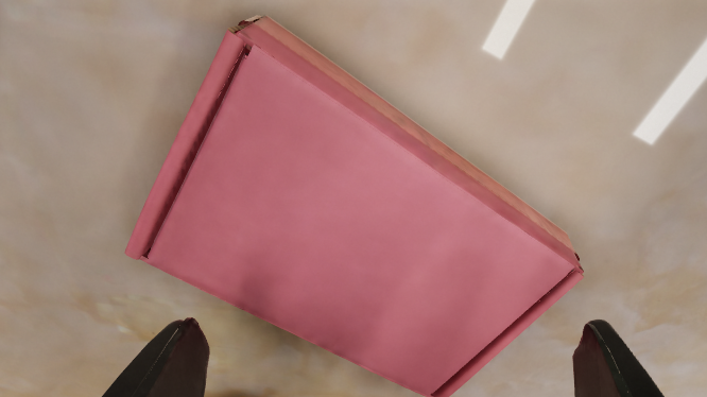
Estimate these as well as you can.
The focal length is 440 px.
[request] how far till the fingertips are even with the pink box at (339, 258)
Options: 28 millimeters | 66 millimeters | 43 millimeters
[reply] 43 millimeters
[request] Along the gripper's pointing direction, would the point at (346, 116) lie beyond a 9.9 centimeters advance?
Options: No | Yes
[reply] No
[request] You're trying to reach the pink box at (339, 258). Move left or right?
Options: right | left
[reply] left
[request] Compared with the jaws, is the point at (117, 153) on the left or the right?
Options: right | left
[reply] left
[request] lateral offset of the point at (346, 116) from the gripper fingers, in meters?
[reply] left: 0.012 meters
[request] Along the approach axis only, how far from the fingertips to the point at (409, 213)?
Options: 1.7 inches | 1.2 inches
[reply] 1.7 inches
